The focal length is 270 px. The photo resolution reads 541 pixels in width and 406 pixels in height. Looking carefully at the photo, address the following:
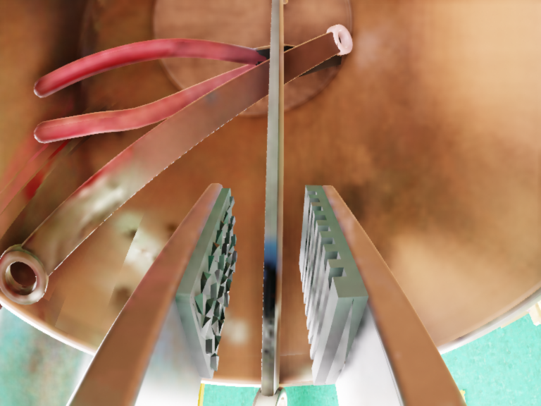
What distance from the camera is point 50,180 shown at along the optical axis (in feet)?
0.233

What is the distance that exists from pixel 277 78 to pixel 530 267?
0.090m

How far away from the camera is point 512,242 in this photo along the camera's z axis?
1.72 inches

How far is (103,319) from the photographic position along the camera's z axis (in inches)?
2.74

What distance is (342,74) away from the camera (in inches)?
5.26

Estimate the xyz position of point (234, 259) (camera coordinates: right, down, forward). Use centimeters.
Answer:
(-1.0, 1.5, 7.0)

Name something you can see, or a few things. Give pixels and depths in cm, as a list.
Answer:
- ring spanner (273,258): 7.0 cm
- pliers (189,47): 7.9 cm

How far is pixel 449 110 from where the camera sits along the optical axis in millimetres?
65

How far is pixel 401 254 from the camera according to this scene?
0.240 ft

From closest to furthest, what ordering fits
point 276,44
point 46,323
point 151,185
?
point 46,323
point 276,44
point 151,185

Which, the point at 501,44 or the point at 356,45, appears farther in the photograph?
the point at 356,45

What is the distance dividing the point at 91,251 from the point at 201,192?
55 millimetres

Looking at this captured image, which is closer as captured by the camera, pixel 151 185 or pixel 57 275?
pixel 57 275

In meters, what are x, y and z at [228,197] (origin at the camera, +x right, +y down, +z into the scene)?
(-0.010, -0.001, 0.062)

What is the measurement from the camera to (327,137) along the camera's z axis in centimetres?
12.4

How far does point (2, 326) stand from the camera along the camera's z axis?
12.7cm

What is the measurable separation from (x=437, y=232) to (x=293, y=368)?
58 millimetres

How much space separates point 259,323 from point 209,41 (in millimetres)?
100
